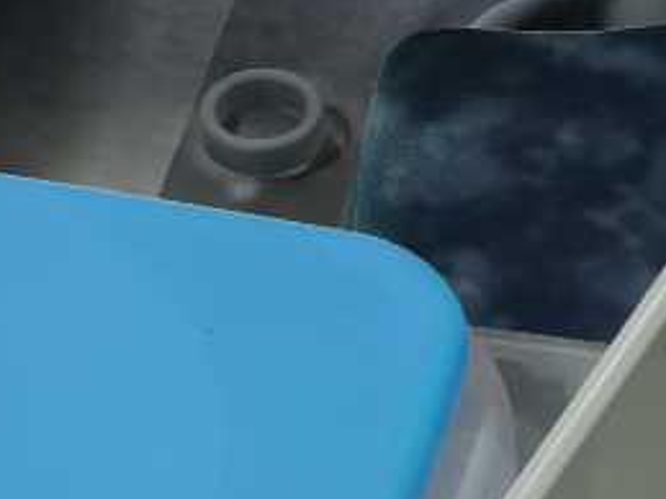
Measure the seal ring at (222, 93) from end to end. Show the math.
Physical size ≈ 2.2 cm
Endpoints: (201, 122), (324, 122)
Apparent size = 324 − 201 = 123 px
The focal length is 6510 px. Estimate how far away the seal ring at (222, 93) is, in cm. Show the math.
Depth = focal length × physical size / apparent size = 6510 × 2.2 / 123 = 116.4 cm
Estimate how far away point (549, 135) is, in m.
1.113
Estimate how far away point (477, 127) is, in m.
1.115
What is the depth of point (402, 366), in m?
0.875
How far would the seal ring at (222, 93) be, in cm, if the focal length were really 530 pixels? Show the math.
Depth = focal length × physical size / apparent size = 530 × 2.2 / 123 = 9.5 cm
